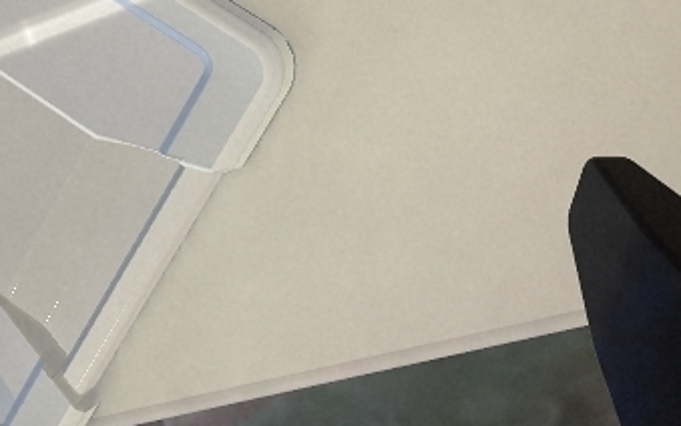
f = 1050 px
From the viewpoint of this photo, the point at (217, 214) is 30.3 centimetres away.
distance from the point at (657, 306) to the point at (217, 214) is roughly 20.8 centimetres
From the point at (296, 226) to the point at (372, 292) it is 2.8 centimetres.
